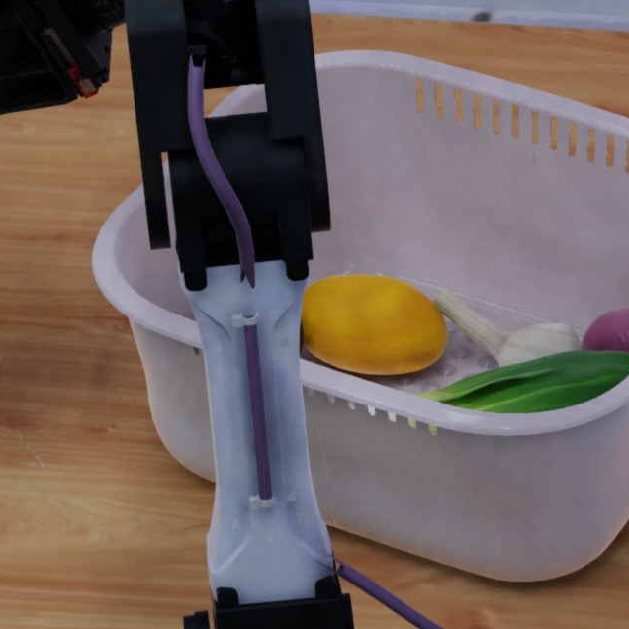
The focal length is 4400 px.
Estimate depth: the yellow mango at pixel (385, 314). Give it in centimetres. Roughly is fine. Write numbers in words.
two hundred sixty-two centimetres

Order the spot at (449, 334) and the spot at (154, 63) by distance to the camera: which is closest?
the spot at (154, 63)

From this vantage point, how far off is the spot at (89, 529) in centimetres? Roughly is fine. Write numbers in words.
two hundred fifty-seven centimetres

depth from camera for the spot at (482, 399)
Give it in centimetres. Roughly is fine. Write numbers in words.
two hundred fifty-three centimetres

How far into the scene is the spot at (546, 261), counting from the camera in centimetres? Roughly is fine. Write numbers in words.
two hundred sixty-six centimetres

For this image, determine the depth of the spot at (610, 217). Give it in centimetres. Roughly is fine. Write numbers in words.
two hundred sixty-two centimetres

Estimate the camera's range to the spot at (79, 482). Give it in centimetres. Roughly is fine. Write numbers in words.
two hundred sixty centimetres

Kindly provide the distance between the yellow mango at pixel (385, 314) and the spot at (546, 261). Give it in centimetres. Roughly is fine. Write numbers in words.
eleven centimetres

